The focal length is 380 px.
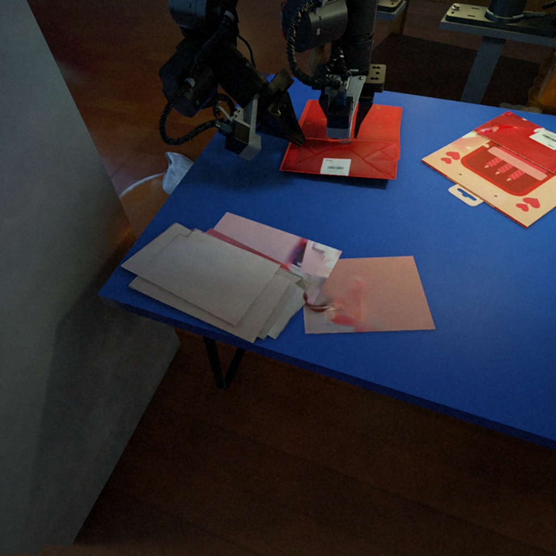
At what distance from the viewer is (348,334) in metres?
0.443

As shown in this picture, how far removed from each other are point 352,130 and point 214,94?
24.4cm

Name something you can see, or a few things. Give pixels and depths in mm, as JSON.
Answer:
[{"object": "off-white rectangular card", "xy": [179, 256], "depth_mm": 513}, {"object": "cream-and-red gift bag", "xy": [524, 153], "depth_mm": 627}]

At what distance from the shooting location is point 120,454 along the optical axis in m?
0.829

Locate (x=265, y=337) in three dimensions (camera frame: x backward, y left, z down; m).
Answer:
(-0.441, 0.015, 0.068)

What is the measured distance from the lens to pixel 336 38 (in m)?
0.485

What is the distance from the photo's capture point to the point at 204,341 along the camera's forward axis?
0.706 m

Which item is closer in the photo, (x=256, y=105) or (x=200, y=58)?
(x=200, y=58)

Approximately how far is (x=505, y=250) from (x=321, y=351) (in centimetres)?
29.2

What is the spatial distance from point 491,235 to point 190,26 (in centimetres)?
49.8

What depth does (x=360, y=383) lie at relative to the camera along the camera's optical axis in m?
0.421

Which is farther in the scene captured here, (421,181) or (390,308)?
(421,181)

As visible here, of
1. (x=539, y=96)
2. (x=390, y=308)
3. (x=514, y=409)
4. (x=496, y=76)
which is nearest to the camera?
(x=514, y=409)

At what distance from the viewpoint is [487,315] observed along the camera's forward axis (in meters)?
0.453

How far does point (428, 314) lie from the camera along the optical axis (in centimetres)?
45.4

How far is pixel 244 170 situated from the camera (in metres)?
0.630

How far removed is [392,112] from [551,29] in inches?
12.47

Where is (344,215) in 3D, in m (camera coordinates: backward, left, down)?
(-0.560, -0.097, -0.092)
